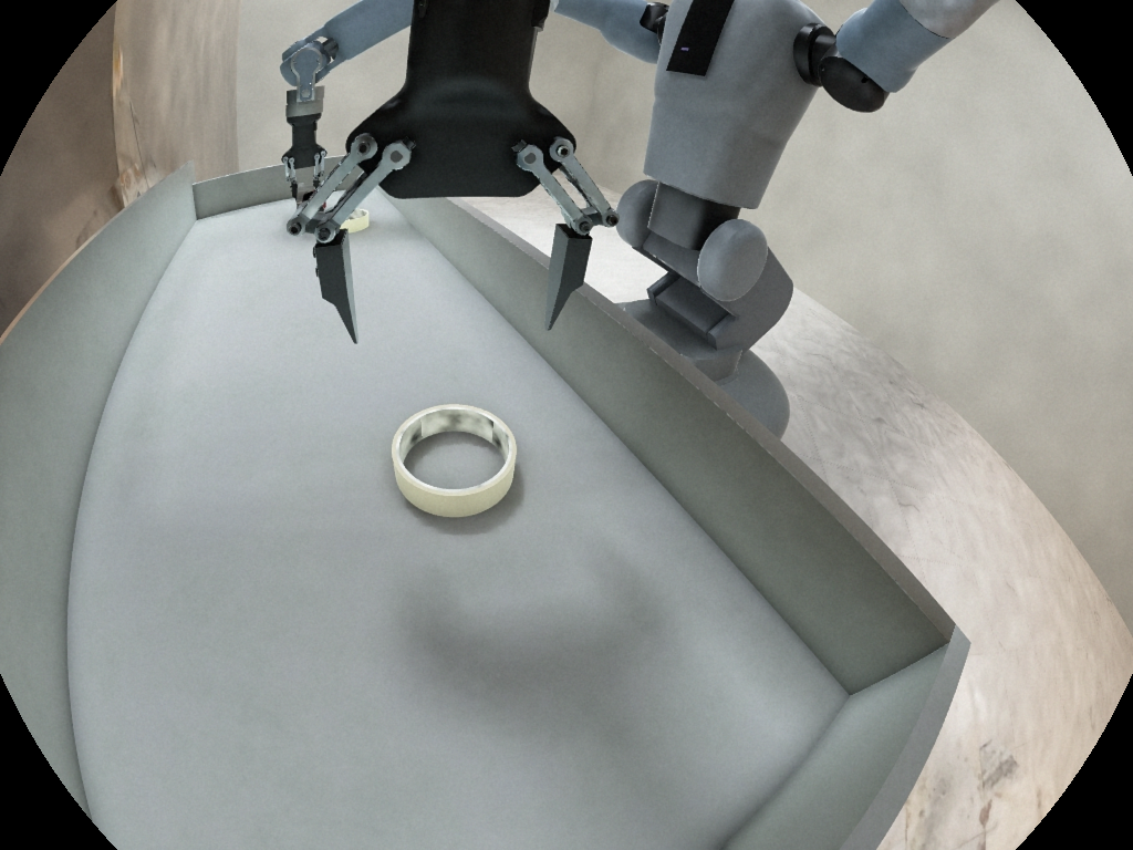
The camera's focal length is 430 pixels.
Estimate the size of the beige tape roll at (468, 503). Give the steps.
True size ≈ 8.1 cm
Edges: (393, 460), (515, 460)
Size in the image = 515 - 393 = 122 px
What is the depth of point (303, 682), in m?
0.165
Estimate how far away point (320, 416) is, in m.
0.303
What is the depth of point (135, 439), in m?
0.234
